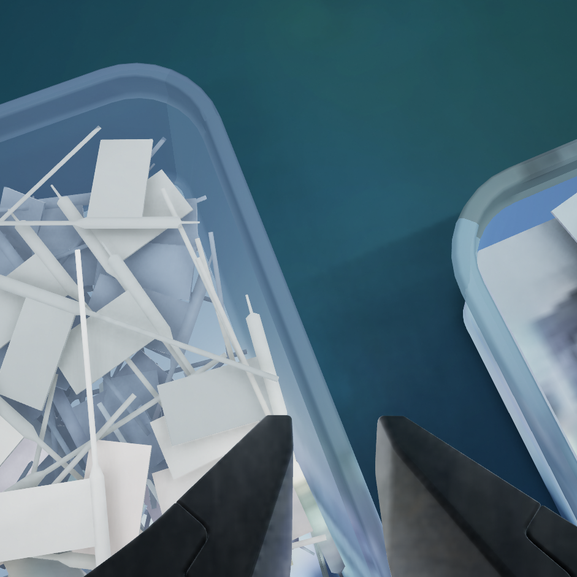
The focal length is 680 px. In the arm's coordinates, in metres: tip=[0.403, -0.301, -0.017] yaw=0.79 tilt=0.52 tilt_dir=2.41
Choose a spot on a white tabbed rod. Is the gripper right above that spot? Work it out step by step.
White tabbed rod: at (107, 195)
Where the gripper would land: (322, 445)
Offset right in the picture ≈ -0.056 m
Offset up in the picture ≈ 0.064 m
Picture right, in the arm's axes = (cos(yaw), sin(yaw)) = (cos(0.79), sin(0.79)) = (0.704, 0.710)
Picture up, in the arm's axes = (-sin(yaw), cos(yaw)) = (-0.710, 0.704)
Move = offset right × picture right + offset up × picture up = -0.056 × (0.704, 0.710) + 0.064 × (-0.710, 0.704) = (-0.085, 0.005) m
Goal = tip + move = (0.403, -0.301) + (-0.085, 0.005) = (0.318, -0.296) m
Length of the move = √((-0.085)² + 0.005²) = 0.085 m
Lined up (within 0.02 m)? 0.085 ≥ 0.02, so no
